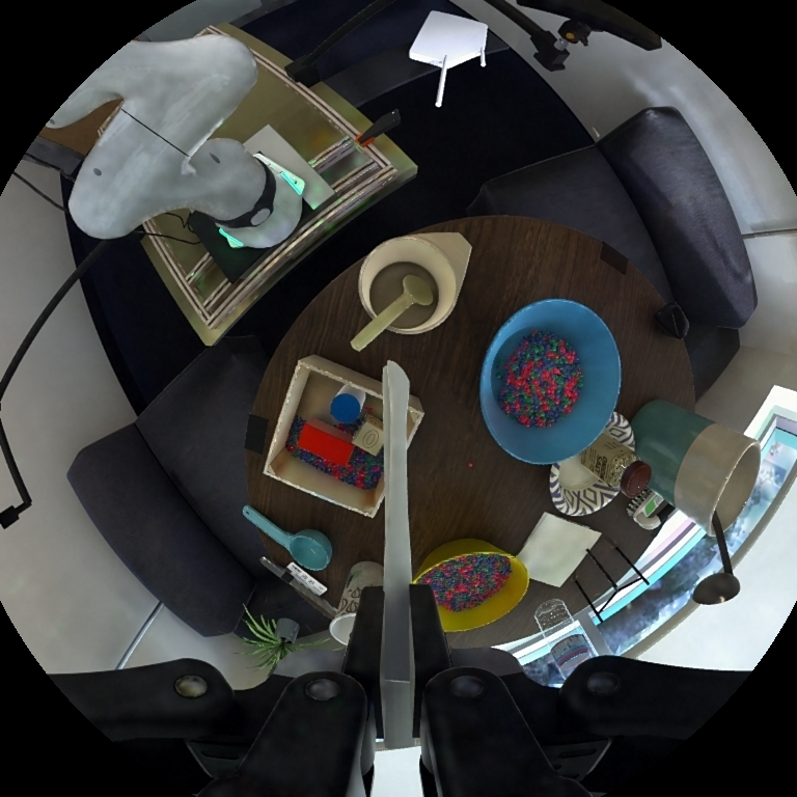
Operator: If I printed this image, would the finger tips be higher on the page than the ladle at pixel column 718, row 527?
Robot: no
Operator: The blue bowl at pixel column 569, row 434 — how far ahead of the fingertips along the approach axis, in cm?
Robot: 25.0 cm
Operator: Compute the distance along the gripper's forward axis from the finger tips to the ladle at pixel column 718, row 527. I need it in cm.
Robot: 13.8 cm
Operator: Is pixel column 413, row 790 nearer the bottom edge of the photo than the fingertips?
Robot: yes
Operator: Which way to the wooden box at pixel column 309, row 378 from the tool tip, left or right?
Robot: left
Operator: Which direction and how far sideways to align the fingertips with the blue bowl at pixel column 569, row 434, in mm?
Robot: 202 mm to the right
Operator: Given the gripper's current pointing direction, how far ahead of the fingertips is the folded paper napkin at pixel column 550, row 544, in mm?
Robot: 355 mm
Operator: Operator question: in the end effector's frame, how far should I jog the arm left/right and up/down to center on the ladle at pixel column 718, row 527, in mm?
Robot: 377 mm to the right / 76 mm down
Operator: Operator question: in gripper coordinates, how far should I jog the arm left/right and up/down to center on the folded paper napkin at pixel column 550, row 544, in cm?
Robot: 23.9 cm to the right / 12.4 cm down
